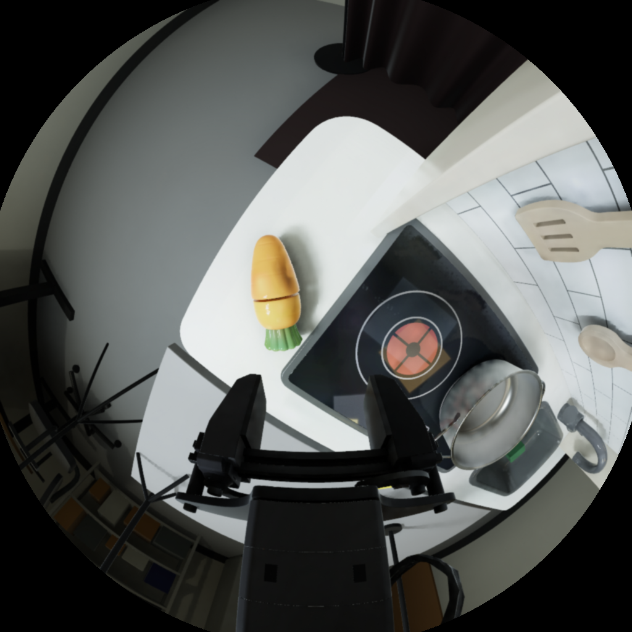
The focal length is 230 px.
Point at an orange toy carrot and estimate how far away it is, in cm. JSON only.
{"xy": [273, 277], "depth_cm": 15.4}
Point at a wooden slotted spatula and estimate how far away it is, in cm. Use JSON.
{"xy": [555, 239], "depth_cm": 7.0}
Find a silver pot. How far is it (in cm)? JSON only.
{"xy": [507, 394], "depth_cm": 19.9}
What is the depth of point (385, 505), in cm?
4.3
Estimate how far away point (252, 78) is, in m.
0.56
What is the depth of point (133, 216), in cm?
70.8
